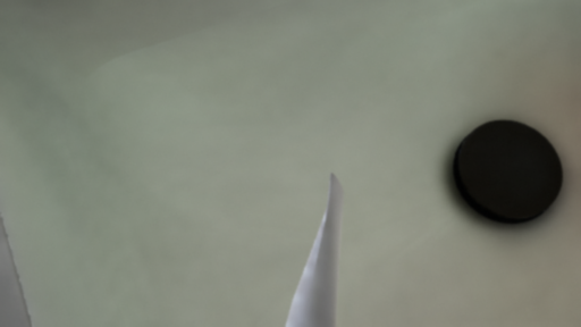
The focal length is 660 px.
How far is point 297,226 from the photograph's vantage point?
1.330ft

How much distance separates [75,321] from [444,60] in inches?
11.37

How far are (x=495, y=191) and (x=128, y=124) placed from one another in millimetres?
229

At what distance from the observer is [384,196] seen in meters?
0.417

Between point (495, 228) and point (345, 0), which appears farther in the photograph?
point (345, 0)

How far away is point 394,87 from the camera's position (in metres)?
0.442

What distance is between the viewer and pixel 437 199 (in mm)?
419

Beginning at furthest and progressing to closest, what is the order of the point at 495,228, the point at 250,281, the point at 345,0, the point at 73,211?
the point at 345,0 → the point at 495,228 → the point at 250,281 → the point at 73,211

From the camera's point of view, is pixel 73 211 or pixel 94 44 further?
pixel 94 44

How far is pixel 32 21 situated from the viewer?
36.7 cm

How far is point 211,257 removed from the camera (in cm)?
39.0

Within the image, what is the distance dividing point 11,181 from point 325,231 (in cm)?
24.6

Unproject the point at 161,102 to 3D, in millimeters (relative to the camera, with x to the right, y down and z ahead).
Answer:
(-81, -38, 417)

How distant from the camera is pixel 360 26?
44.6 centimetres

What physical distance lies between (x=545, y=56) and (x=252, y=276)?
254mm

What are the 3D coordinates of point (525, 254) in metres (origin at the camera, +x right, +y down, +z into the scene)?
(0.144, 0.056, 0.407)

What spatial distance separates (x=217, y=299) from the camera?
0.380 m
